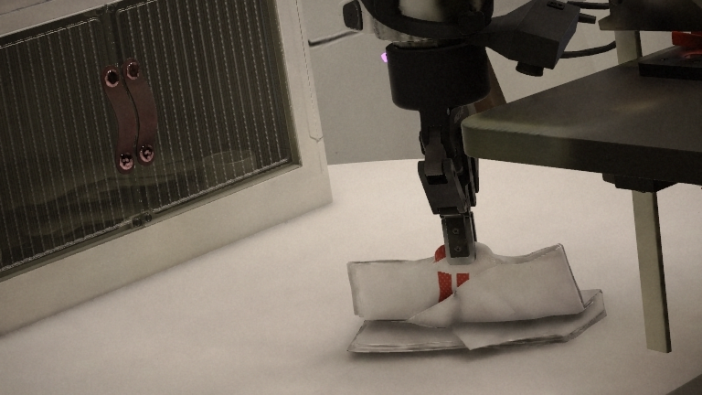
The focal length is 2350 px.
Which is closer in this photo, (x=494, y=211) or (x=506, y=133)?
(x=506, y=133)

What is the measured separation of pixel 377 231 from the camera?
2163 mm

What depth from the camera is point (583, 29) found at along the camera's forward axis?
9.629 feet

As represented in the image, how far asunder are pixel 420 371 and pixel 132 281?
1.367 ft

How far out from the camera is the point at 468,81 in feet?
5.70

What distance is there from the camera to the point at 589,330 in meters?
1.82

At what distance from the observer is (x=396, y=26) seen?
5.641 feet

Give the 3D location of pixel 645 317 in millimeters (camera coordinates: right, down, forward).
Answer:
(201, 82, 1601)

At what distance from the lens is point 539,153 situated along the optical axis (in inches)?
53.75

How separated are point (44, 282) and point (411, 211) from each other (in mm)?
371

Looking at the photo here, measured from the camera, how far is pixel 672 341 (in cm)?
176.7

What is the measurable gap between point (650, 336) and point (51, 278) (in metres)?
0.64

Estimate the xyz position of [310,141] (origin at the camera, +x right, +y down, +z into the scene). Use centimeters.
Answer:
(-3.9, -5.4, 225.3)

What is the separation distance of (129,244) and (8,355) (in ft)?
0.62

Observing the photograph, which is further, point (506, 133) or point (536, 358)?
point (536, 358)

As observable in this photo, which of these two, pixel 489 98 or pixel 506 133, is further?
pixel 489 98

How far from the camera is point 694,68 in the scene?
1.45m
